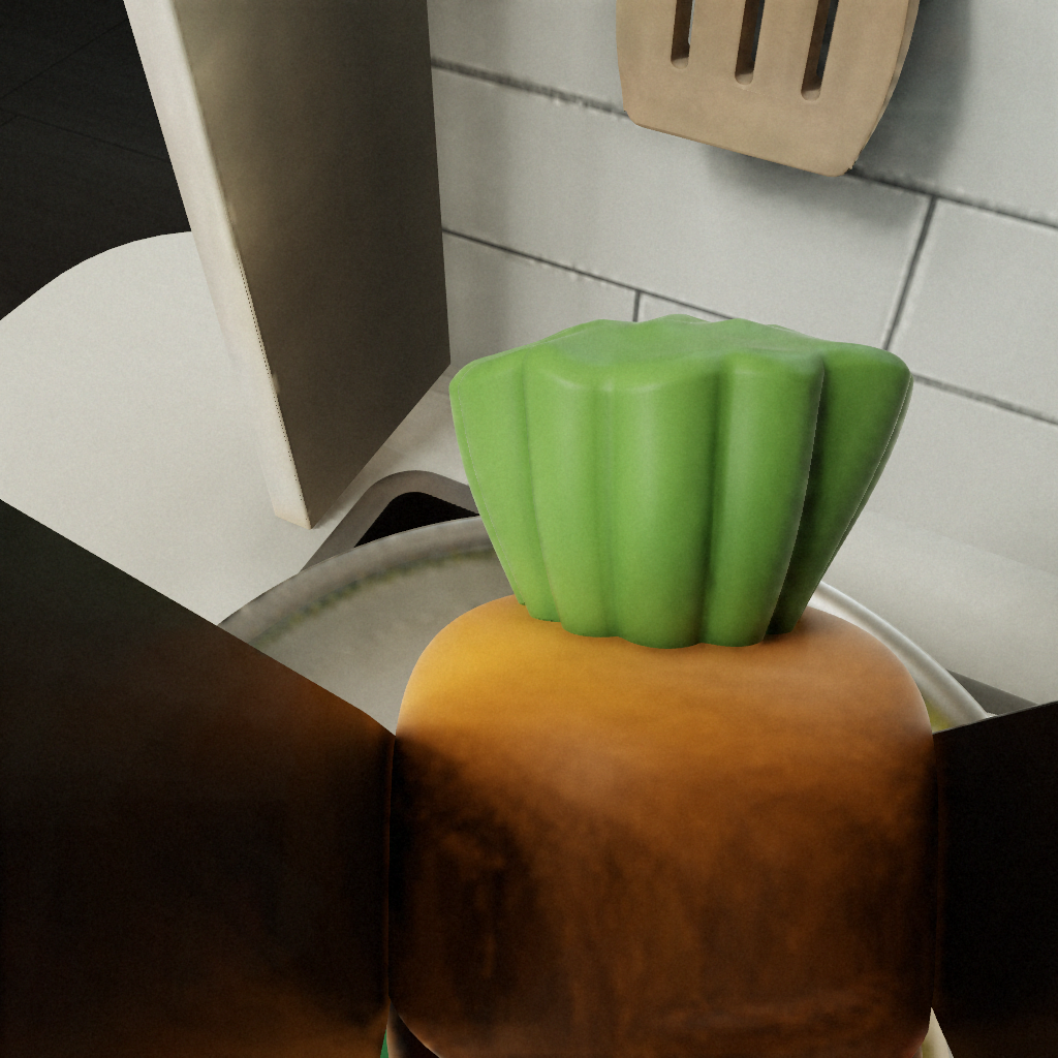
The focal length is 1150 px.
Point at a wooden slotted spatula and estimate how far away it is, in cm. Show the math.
Pixel: (703, 94)
Opposite edges: (621, 88), (894, 88)
Apparent size = 894 - 621 = 273 px
Physical size ~ 4.1 cm
Distance = focal length * physical size / apparent size = 1150 * 4.1 / 273 = 17.3 cm
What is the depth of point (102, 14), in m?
1.585
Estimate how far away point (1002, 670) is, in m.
0.218
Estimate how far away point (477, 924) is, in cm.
6.5
